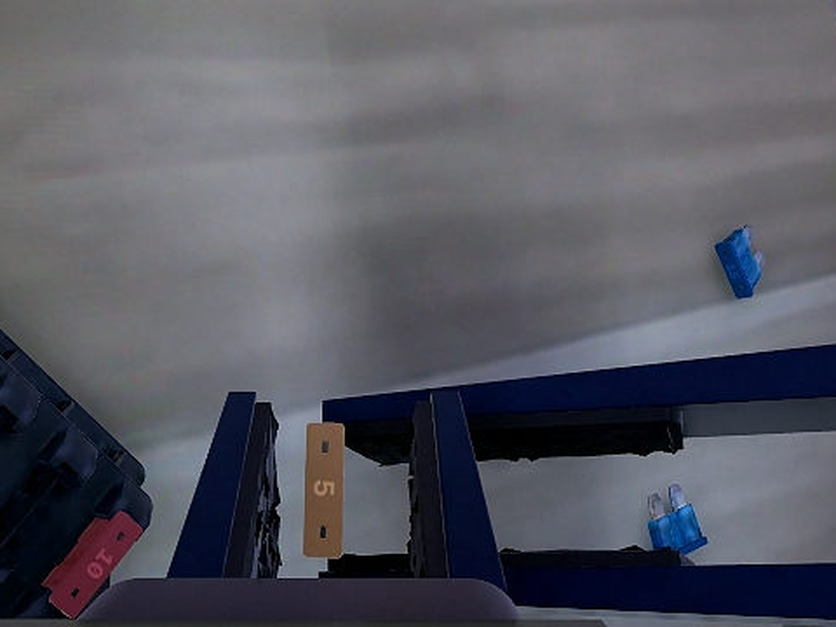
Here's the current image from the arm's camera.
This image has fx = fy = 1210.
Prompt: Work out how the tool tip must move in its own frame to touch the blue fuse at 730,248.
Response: In the gripper's frame, the offset from the fingertips to the blue fuse at 730,248 is 11.1 cm right, 4.2 cm down and 19.9 cm forward.

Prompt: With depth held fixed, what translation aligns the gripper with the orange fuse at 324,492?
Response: Move the gripper 0.3 cm left and 0.5 cm down.

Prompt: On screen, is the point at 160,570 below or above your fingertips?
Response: In the photo, the point at 160,570 is below the fingertips.

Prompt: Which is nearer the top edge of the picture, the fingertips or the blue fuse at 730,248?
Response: The blue fuse at 730,248 is nearer the top of the picture than the fingertips.

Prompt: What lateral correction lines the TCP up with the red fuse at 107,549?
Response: 4.2 cm left, roughly.

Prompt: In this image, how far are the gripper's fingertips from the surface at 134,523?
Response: I'd put it at 6.1 cm.

